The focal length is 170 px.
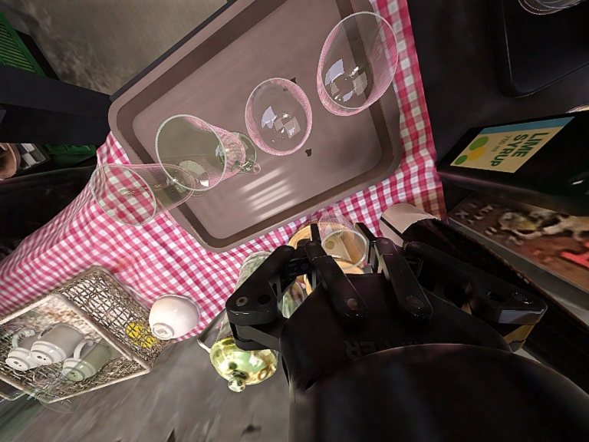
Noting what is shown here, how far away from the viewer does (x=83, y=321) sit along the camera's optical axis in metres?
0.45

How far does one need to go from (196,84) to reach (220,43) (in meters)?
0.07

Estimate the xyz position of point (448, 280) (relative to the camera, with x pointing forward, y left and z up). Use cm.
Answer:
(9.7, -8.6, -3.3)

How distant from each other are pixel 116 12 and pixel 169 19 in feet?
0.78

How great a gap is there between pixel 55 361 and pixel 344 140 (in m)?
0.84

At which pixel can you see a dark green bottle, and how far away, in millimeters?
(557, 145), 167 millimeters

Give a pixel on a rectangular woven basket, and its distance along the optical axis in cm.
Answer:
[87, 302], 34.4 cm

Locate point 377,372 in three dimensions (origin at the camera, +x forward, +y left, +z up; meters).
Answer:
(0.035, -0.017, -0.031)

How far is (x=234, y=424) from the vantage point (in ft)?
0.82

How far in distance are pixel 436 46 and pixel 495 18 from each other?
0.06 m

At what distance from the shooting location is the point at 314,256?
109 millimetres

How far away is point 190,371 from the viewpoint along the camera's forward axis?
1.215 ft

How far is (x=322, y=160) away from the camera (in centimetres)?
30.6

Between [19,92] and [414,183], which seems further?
[19,92]

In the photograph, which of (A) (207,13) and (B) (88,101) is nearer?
(B) (88,101)

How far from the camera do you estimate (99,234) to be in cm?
35.3

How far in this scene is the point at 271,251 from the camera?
0.39m

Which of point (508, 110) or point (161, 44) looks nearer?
point (508, 110)

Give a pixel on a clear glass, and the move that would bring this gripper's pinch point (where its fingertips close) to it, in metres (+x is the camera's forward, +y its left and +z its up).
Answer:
(274,114), offset (0.103, 0.071, 0.177)

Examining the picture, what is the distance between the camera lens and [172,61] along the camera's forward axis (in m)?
0.25
